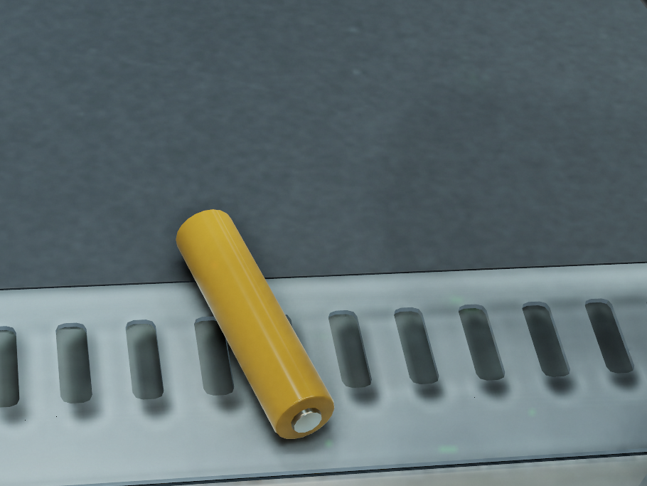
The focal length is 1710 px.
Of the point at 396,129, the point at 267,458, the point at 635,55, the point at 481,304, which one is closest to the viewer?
the point at 267,458

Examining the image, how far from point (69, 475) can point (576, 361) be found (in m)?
0.087

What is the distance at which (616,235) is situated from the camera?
307 mm

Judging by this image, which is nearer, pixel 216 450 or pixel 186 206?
pixel 216 450

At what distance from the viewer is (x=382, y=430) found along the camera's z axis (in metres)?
0.270

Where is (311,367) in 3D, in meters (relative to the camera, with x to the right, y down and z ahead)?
(-0.002, 0.019, 0.265)

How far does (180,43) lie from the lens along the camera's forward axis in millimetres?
330

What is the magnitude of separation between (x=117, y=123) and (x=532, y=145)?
78 mm

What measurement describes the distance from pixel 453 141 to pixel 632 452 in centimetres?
7.4

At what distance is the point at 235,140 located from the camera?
31.3cm

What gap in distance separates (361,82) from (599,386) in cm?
8.1

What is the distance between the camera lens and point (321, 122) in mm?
319

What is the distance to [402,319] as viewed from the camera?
28.9cm

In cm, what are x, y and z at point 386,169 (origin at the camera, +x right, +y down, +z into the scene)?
(1.1, -1.3, 31.2)

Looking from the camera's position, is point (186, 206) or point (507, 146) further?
point (507, 146)

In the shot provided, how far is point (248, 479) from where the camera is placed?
0.262 m

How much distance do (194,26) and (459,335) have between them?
8.9 centimetres

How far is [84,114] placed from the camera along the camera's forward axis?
0.313m

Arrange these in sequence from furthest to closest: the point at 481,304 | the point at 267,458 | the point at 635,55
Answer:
1. the point at 635,55
2. the point at 481,304
3. the point at 267,458

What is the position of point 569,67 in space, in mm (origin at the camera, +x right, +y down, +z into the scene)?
(49, -35, 338)

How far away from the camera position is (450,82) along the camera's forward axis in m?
0.331

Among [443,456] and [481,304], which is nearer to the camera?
[443,456]
